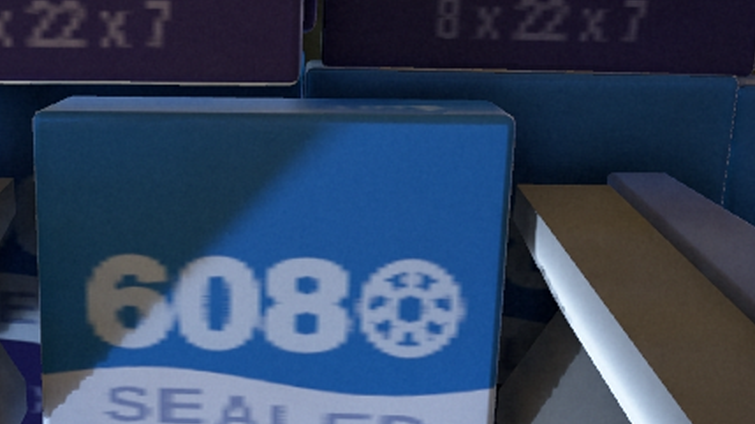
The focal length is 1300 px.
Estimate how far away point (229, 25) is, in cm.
9.5
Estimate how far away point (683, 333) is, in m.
0.071
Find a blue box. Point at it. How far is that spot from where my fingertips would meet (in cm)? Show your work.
Where the fingertips would meet: pixel (260, 299), depth ≈ 11.3 cm
Blue box: pixel (326, 324), depth ≈ 10.1 cm
Forward = object depth - fingertip depth = 10.1 - 11.3 = -1.2 cm
Right of the fingertips ≈ 0.5 cm
Down from the fingertips ≈ 0.3 cm
Straight-line distance = sqrt(forward^2 + right^2 + down^2) = sqrt((-1.2)^2 + 0.5^2 + 0.3^2) = 1.3 cm
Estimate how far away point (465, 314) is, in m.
0.100
